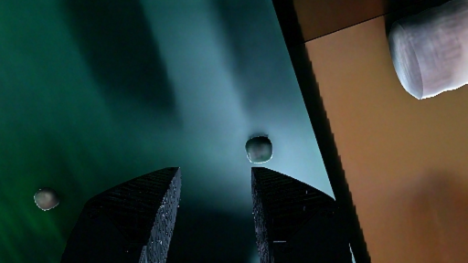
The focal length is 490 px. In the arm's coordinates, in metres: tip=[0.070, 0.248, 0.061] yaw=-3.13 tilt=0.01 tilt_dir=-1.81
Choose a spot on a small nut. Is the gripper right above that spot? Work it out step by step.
Small nut: pixel (47, 200)
Where the gripper would land: (218, 143)
Error right in the image ≈ -0.090 m
Error up in the image ≈ -0.030 m
Image right, in the arm's axes = (cos(yaw), sin(yaw)) = (cos(-3.13), sin(-3.13)) = (-1.000, -0.012)
Image up, in the arm's axes = (-sin(yaw), cos(yaw)) = (0.012, -1.000)
Move = error right × image right + error up × image up = -0.090 × (-1.000, -0.012) + (-0.030) × (0.012, -1.000) = (0.090, 0.031) m
Goal = tip + move = (0.070, 0.248) + (0.090, 0.031) = (0.160, 0.279) m
Distance to move = √(0.090² + 0.031²) = 0.095 m
Lined up (within 0.02 m)? 0.095 ≥ 0.02, so no
